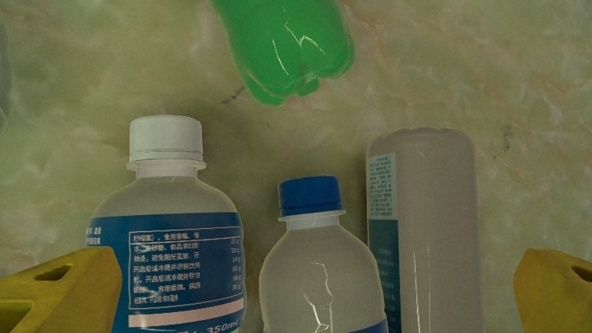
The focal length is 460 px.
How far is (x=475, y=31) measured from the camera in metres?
0.322

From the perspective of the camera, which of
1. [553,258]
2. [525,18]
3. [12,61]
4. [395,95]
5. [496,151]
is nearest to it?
[553,258]

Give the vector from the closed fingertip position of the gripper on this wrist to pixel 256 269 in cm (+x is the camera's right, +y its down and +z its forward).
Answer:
(-2.7, 3.0, 13.5)

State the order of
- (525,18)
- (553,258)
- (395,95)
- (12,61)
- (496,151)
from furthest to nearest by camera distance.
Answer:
(525,18), (496,151), (395,95), (12,61), (553,258)

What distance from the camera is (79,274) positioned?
91 mm

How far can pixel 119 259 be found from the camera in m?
0.165

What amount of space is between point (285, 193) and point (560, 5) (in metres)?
0.290

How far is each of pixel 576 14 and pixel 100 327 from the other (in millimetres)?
407

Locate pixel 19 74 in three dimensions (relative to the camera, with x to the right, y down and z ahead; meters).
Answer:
(-0.128, -0.043, 0.212)

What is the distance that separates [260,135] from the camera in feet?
0.828

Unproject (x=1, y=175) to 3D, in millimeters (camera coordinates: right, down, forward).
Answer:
(-131, 4, 204)

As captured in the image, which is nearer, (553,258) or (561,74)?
(553,258)

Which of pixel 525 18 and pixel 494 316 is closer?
pixel 494 316

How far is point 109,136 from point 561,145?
30.9 cm

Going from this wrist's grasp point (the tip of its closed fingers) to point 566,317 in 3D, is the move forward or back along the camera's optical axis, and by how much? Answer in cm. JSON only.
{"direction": "back", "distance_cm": 1.7}

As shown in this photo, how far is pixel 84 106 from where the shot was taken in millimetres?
221

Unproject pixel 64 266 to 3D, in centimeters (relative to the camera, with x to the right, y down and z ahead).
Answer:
(-4.7, 2.0, 9.4)

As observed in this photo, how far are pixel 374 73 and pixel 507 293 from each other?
0.168 metres

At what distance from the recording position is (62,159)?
0.702 feet

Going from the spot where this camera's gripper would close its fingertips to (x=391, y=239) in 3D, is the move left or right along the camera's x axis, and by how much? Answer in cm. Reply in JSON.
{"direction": "right", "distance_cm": 4.3}

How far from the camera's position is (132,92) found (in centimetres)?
23.0

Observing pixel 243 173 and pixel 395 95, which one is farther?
pixel 395 95

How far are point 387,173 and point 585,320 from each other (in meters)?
0.156

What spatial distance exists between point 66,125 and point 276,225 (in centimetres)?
11.5

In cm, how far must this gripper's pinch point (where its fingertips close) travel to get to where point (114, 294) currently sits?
4.9

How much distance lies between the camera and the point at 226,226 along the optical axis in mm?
181

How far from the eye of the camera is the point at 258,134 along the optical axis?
0.826 ft
